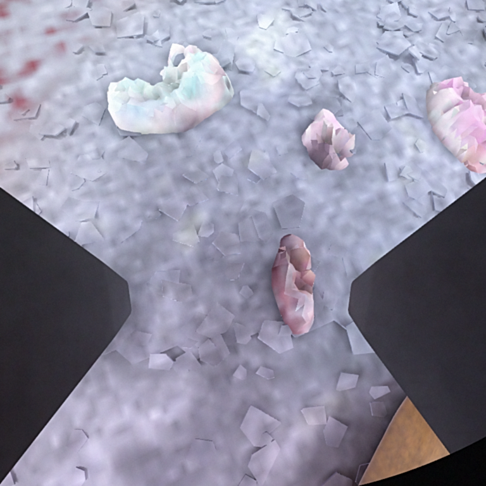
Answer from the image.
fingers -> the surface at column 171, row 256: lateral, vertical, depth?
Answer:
29 millimeters left, then 4 millimeters up, then 26 millimeters forward.
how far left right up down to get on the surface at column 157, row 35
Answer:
42 millimeters left, then 101 millimeters up.
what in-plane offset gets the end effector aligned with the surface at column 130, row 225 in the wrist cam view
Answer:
46 millimeters left, then 17 millimeters up.
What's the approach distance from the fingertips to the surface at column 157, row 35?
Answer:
82 millimeters.
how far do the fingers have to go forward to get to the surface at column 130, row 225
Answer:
30 millimeters.
